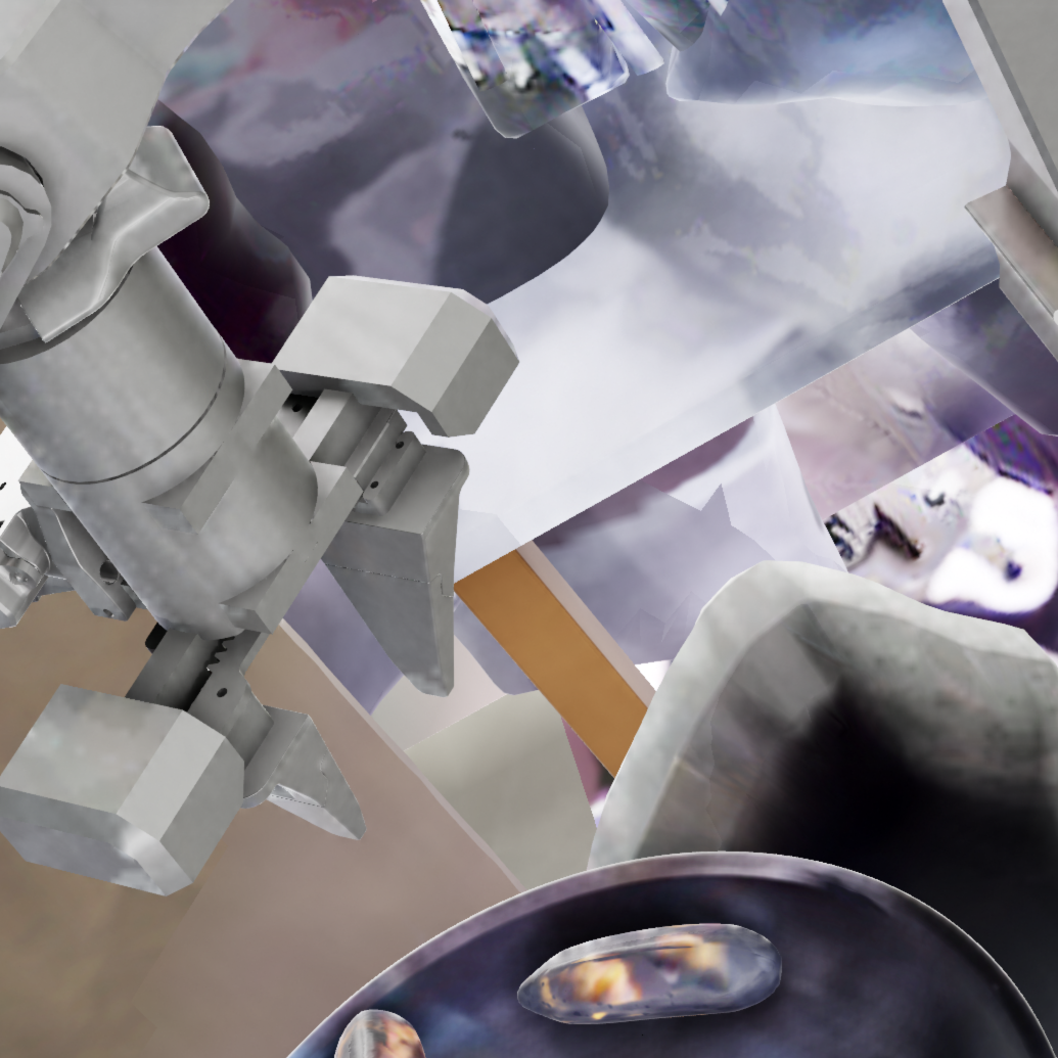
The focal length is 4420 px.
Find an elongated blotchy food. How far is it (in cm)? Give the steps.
Location: (592, 977)
Opposite edges: (645, 929), (653, 1019)
Span in pixels = √((653 - 645)² + (1019 - 929)²) = 90 px
True span ≈ 2.7 cm
Depth = focal length × true span / span in pixels = 4420 × 2.7 / 90 = 132.6 cm
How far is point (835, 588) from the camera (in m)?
1.65
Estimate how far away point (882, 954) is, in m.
1.30
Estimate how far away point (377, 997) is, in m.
1.37
